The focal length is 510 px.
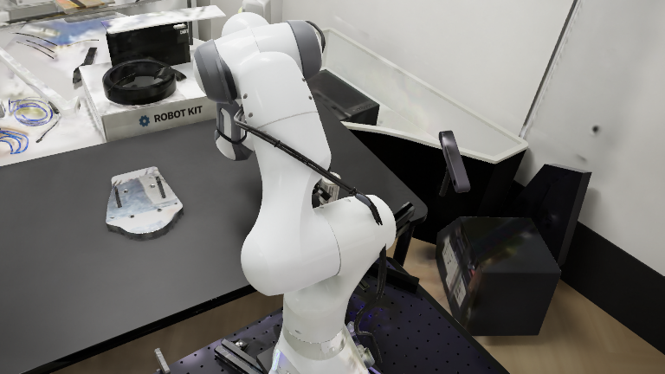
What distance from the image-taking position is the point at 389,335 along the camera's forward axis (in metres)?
1.130

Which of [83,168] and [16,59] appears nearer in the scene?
[83,168]

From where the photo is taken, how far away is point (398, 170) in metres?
2.216

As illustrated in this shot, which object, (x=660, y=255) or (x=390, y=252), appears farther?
(x=390, y=252)

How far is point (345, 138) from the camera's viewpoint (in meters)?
1.695

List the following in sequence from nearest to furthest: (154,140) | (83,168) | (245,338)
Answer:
1. (245,338)
2. (83,168)
3. (154,140)

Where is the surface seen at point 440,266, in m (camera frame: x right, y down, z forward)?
(0.475, 0.349, 2.257)

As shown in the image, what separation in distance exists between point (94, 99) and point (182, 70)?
0.318 meters

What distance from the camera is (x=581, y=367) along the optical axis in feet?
6.475

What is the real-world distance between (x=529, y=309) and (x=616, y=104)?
81.6cm

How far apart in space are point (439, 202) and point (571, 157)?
559mm

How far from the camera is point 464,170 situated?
130.1 cm

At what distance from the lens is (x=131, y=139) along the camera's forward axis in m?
1.576

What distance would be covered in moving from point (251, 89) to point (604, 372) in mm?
1888

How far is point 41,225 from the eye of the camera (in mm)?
1277

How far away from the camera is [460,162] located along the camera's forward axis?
4.301 feet

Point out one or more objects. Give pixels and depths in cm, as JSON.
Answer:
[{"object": "silver metal plate", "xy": [140, 198], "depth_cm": 135.8}, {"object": "black coiled strap", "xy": [132, 85], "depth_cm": 162.7}]

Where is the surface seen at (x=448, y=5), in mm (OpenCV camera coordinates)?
(511, -795, 2246)
